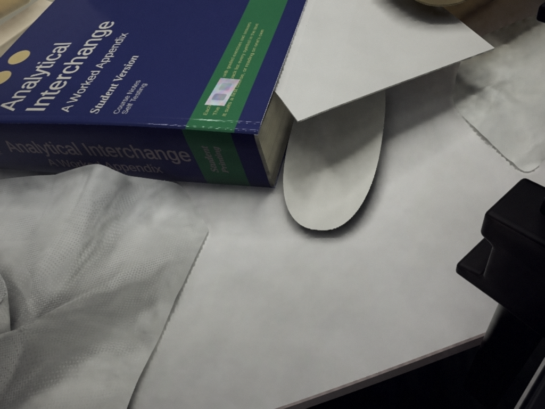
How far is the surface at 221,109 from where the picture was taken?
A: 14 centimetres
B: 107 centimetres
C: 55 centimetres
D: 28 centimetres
D: 28 centimetres

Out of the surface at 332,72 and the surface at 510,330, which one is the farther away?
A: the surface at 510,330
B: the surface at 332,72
B: the surface at 332,72

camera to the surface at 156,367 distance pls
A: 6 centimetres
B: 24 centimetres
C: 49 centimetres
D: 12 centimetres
B: 24 centimetres

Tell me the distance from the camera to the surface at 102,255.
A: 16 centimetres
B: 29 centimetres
B: 29 centimetres

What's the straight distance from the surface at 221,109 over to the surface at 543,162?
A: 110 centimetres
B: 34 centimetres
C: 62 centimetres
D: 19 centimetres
D: 19 centimetres

